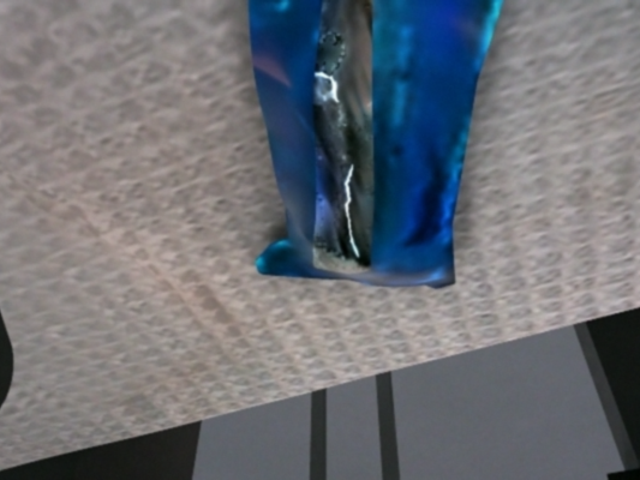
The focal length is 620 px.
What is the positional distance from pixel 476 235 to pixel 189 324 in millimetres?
106

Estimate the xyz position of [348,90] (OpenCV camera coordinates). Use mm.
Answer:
(6, -29, 121)

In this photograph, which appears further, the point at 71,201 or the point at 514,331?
the point at 514,331

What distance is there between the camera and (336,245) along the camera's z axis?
152mm

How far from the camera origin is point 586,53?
0.149m

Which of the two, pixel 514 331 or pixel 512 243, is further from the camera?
pixel 514 331

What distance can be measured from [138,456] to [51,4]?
1.465ft

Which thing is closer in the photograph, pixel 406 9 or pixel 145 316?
pixel 406 9

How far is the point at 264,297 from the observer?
21.3 centimetres

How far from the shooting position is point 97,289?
0.210 metres

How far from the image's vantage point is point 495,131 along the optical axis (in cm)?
16.5

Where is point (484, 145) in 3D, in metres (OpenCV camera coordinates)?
(0.045, -0.026, 0.168)

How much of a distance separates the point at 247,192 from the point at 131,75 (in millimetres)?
46

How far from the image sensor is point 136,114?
0.530 feet

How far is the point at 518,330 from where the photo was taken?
0.730 feet

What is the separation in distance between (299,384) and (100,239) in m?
0.101

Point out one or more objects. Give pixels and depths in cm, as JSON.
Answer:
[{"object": "blue plastic packet", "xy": [374, 124], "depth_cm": 12.9}]

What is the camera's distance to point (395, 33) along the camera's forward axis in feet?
0.393
